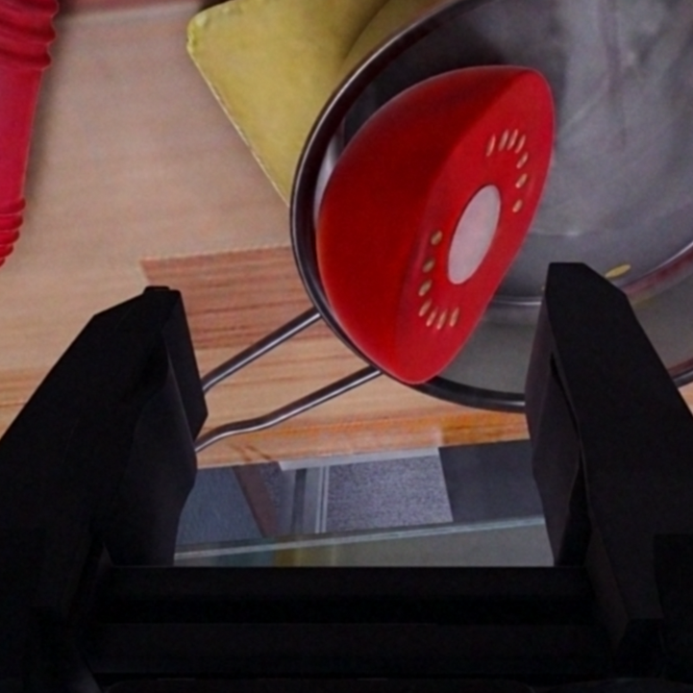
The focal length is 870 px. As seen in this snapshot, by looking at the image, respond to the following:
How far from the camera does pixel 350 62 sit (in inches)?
5.82

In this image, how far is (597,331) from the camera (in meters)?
0.108

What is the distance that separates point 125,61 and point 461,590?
123 millimetres

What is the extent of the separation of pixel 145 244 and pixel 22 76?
53mm

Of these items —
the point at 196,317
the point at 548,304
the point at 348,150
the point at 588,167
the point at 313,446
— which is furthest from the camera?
the point at 313,446

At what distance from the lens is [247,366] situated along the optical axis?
0.758ft

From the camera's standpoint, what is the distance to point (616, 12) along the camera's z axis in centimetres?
14.9

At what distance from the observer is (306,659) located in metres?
0.091

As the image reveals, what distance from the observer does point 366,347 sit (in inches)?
5.62

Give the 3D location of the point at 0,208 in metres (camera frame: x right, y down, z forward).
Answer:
(-0.069, -0.028, 0.178)

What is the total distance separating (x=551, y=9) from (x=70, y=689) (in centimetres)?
12.8

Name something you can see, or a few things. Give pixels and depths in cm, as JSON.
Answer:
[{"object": "red tomato", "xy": [445, 238], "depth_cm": 13.7}]

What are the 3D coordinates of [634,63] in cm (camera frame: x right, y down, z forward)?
(5.4, -5.3, 15.6)

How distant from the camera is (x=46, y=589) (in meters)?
0.089

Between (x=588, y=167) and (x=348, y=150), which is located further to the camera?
(x=588, y=167)

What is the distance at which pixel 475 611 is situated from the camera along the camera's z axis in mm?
96

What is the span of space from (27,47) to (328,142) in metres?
0.058

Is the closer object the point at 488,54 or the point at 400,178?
the point at 400,178
